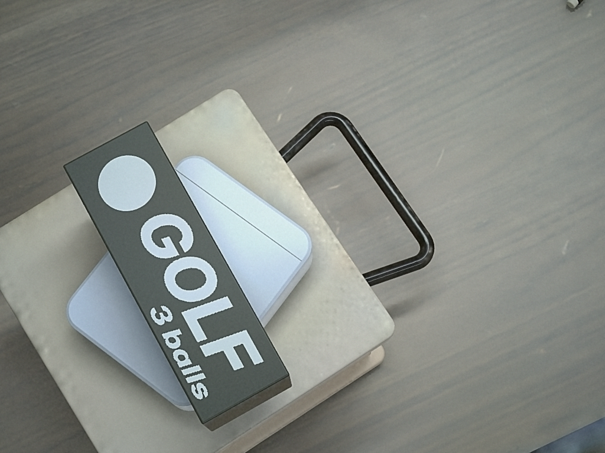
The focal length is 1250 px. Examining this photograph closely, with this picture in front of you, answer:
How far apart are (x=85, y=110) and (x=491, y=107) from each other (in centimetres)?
24.0

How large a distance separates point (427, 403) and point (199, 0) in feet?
0.905

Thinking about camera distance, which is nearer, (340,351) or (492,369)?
(340,351)

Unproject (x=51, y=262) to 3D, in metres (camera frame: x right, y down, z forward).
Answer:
(-0.121, 0.018, 0.604)

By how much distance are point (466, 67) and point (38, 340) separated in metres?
0.306

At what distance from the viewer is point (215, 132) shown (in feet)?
2.029

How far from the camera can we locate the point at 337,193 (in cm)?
72.5

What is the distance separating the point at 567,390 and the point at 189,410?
231 mm

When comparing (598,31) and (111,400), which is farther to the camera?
(598,31)

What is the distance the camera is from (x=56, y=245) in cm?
60.6

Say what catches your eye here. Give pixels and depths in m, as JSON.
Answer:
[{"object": "drawer", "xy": [347, 131], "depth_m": 0.683}, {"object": "black box", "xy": [145, 254], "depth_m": 0.532}]

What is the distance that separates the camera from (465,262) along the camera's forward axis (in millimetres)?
714

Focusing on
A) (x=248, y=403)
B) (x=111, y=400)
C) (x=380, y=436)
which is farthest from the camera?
(x=380, y=436)

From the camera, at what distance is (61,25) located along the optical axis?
2.471ft

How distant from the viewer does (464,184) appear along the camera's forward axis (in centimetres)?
72.5

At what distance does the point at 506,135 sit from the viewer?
732mm

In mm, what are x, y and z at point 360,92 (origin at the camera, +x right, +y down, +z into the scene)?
(34, -79, 739)

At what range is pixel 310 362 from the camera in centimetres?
59.1
